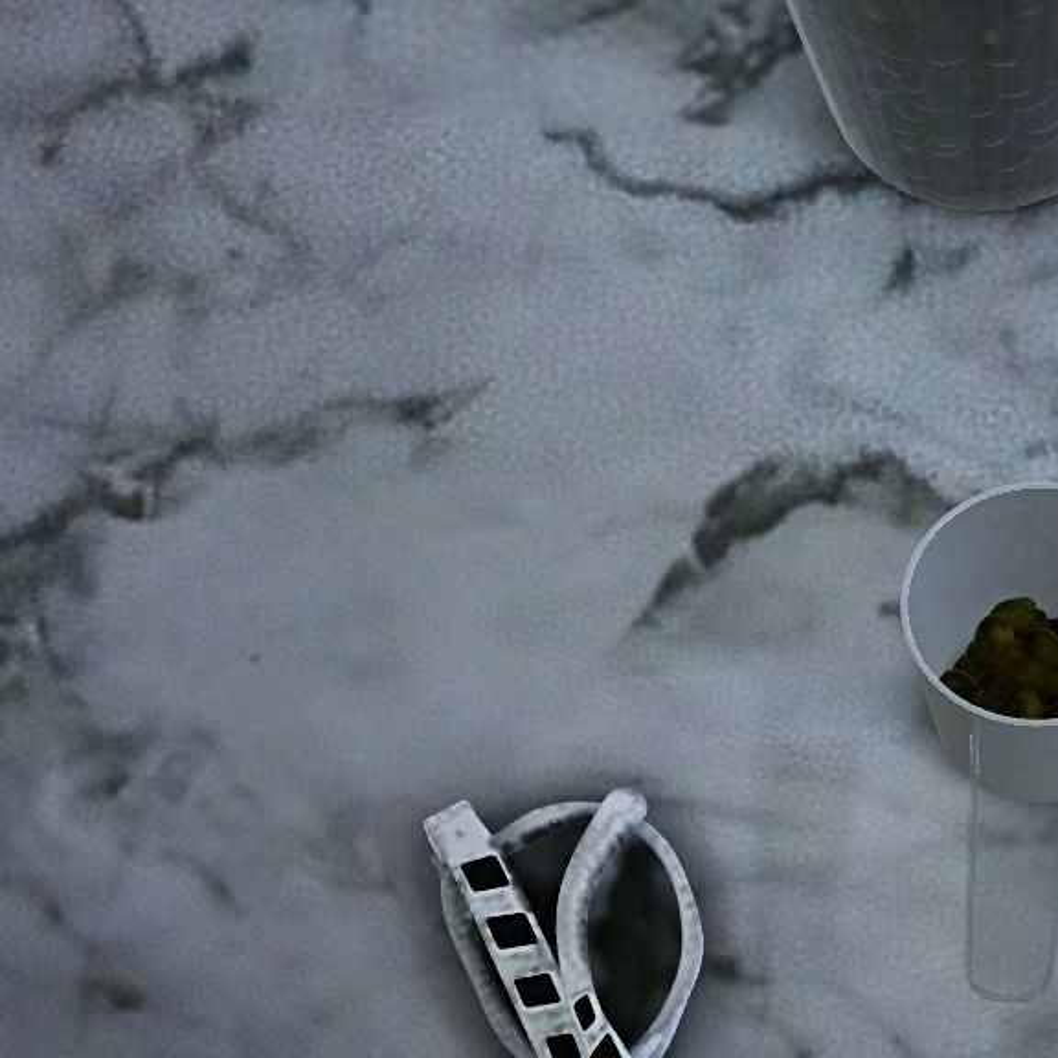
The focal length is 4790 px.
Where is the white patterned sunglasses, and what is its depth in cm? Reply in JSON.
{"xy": [603, 917], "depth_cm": 85.3}
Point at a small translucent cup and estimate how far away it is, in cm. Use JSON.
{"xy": [1038, 730], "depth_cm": 81.5}
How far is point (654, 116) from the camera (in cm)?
92.3
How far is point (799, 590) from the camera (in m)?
0.88
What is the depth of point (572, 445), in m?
0.90
